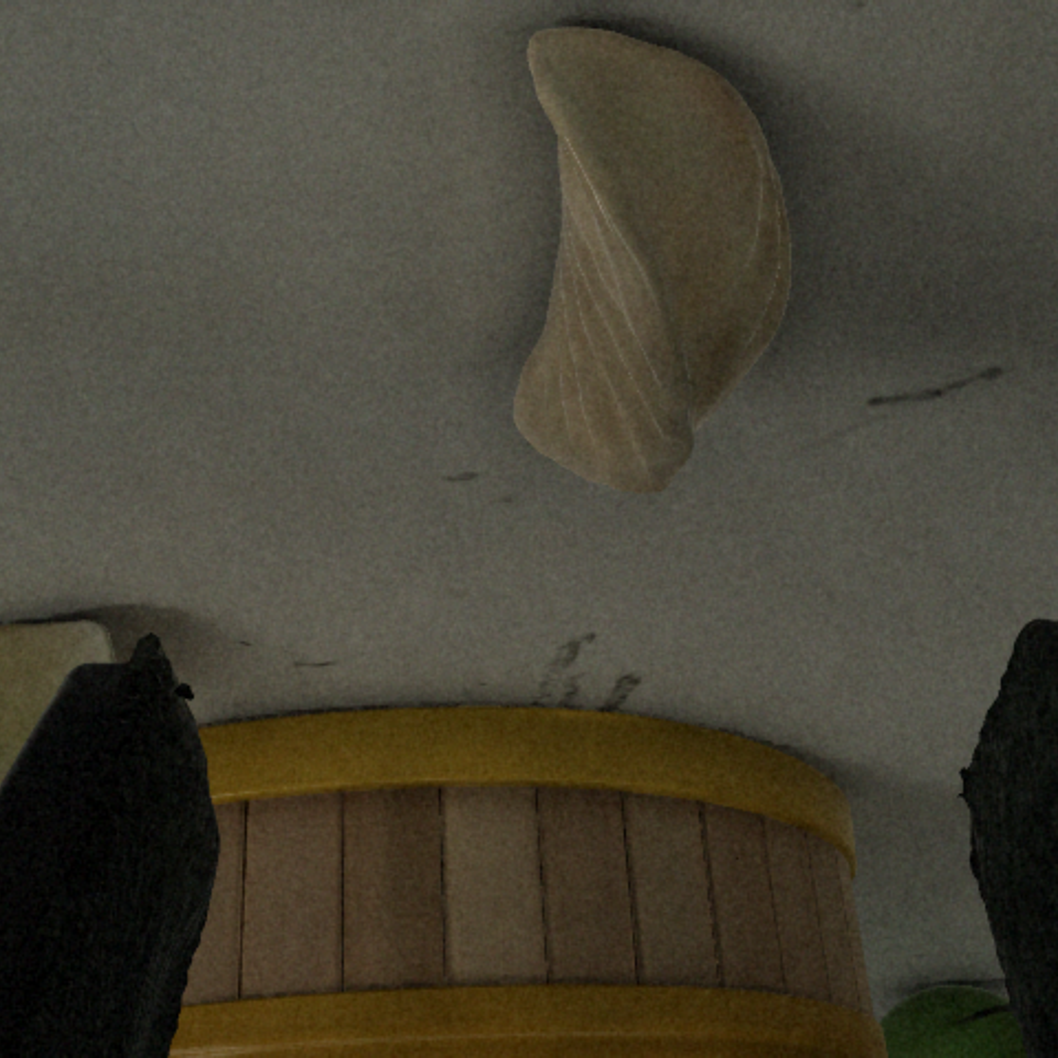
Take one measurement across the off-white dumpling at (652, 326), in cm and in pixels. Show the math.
True size ≈ 4.2 cm
Endpoints: (646, 493), (663, 46)
Size in pixels = √((663 − 646)² + (493 − 46)²) = 447 px
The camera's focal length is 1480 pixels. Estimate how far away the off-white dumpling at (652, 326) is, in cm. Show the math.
Distance = focal length × true size ÷ size in pixels = 1480 × 4.2 ÷ 447 = 13.9 cm
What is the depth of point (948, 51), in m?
0.14
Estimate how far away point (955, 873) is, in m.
0.42
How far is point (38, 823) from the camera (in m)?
0.08
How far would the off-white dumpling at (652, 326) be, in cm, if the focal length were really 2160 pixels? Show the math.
Distance = focal length × true size ÷ size in pixels = 2160 × 4.2 ÷ 447 = 20.3 cm
